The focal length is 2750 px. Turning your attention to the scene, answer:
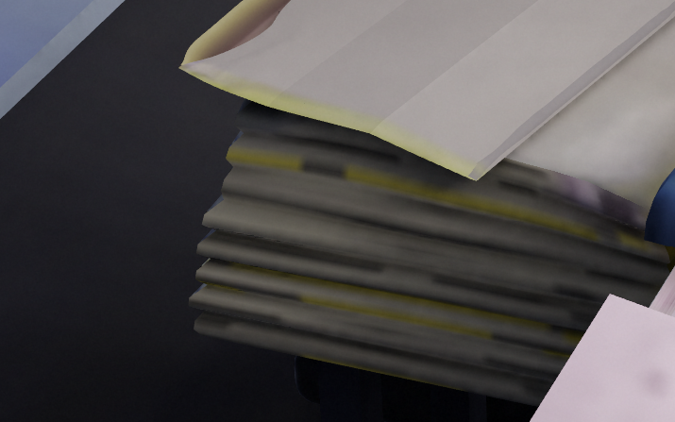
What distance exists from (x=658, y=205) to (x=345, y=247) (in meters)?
0.422

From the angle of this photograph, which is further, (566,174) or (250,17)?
(250,17)

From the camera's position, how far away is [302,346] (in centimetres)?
225.0

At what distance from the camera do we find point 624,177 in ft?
6.855

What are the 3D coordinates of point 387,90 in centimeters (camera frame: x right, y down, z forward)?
(3.9, -9.4, 214.5)

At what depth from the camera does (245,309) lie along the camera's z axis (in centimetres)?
224.6

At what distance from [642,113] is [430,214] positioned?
7.27 inches

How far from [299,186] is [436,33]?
6.62 inches

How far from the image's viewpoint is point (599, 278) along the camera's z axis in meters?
2.103

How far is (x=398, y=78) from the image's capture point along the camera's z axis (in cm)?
215.9

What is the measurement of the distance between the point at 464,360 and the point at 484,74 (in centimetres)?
22.8

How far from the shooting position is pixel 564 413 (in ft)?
5.508

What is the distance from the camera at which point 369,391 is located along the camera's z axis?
2.370 meters

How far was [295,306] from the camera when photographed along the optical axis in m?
2.235

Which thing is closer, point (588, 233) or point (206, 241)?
point (588, 233)

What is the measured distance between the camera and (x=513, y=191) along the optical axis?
2103mm

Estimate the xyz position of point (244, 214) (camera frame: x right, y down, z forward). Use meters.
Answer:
(-0.074, 0.003, 2.211)

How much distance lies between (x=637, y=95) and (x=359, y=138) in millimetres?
224

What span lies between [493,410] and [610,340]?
0.984m

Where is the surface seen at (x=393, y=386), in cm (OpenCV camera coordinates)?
(5.6, 17.6, 275.6)
